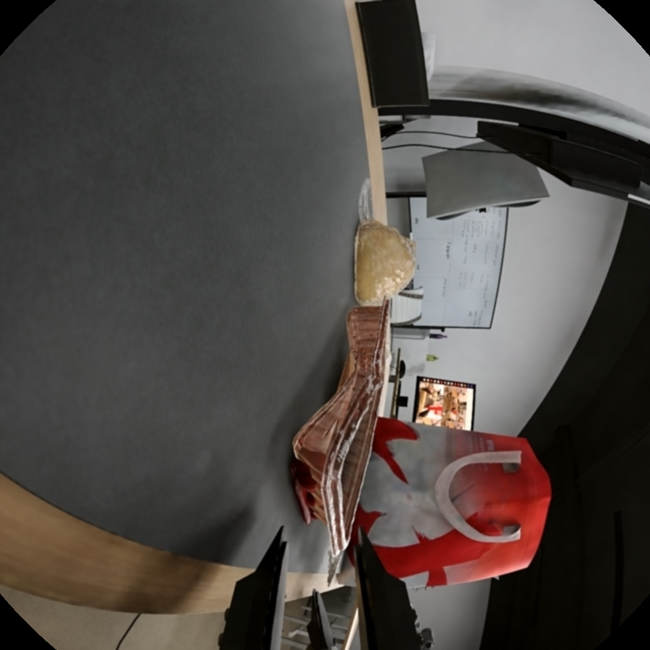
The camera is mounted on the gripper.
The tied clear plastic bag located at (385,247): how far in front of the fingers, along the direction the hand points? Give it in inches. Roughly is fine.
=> 7in
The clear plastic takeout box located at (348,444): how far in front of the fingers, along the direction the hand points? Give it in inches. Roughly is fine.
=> 1in
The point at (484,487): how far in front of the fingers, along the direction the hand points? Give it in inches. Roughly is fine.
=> 7in
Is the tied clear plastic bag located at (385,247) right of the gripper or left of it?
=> right
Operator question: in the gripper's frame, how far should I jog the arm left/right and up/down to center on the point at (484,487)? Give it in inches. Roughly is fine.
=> 8in to the right, 7in down
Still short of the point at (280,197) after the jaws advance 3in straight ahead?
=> no
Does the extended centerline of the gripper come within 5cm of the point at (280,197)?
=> no
